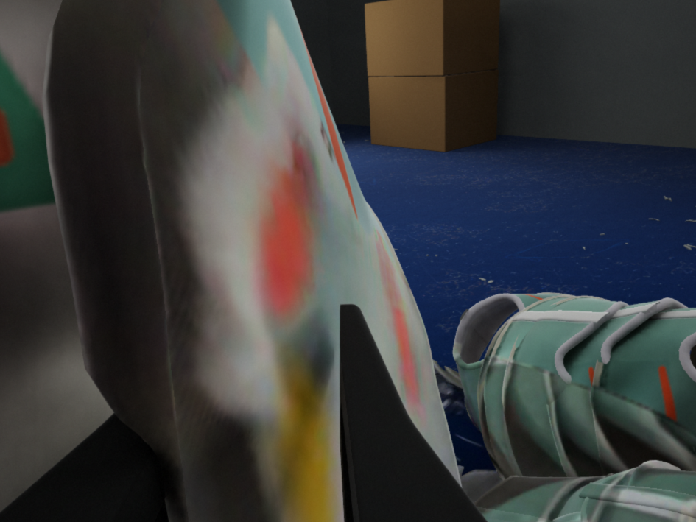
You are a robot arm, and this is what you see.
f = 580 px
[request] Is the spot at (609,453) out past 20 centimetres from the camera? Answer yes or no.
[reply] Yes
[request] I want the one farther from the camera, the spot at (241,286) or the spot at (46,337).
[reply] The spot at (46,337)
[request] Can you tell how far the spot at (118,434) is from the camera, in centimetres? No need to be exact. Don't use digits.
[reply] Seven centimetres
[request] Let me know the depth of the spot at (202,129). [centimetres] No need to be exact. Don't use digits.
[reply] Seven centimetres
